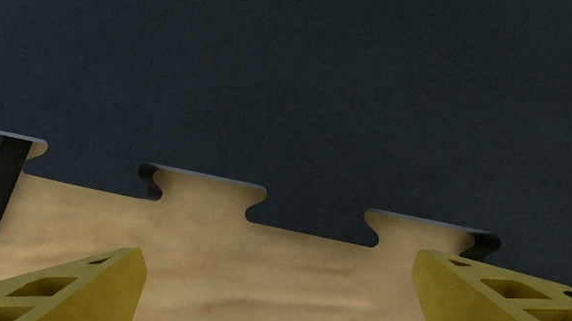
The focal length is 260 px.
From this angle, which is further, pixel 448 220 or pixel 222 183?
pixel 222 183

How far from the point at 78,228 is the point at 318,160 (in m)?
0.149

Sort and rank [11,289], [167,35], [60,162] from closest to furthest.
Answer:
[11,289] → [60,162] → [167,35]

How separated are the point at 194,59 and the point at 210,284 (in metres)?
0.130

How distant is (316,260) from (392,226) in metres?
0.048

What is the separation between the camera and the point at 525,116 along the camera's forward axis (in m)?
0.149

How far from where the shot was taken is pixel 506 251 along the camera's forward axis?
0.426 ft

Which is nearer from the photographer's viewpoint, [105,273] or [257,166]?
[105,273]

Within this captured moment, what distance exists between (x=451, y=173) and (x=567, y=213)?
6.0 centimetres

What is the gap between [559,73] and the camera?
0.514ft

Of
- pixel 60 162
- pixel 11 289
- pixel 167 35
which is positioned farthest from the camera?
pixel 167 35

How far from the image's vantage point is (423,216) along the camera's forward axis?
0.433 feet

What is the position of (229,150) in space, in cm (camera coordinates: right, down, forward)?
(-3.0, -0.5, 13.6)

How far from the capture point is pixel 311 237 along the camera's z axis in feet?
0.492

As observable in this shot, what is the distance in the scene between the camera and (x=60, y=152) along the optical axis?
0.132 m

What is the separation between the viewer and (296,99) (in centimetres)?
14.5

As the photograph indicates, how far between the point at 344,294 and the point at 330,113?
0.100 m

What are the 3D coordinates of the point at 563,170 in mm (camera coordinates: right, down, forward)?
(148, 6, 142)

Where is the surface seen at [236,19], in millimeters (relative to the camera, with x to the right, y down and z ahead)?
(-31, -86, 156)

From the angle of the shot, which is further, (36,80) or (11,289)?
(36,80)

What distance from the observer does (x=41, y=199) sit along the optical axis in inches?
6.13

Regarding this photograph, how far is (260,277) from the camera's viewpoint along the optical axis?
5.69 inches

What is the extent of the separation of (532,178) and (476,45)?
3.26 inches
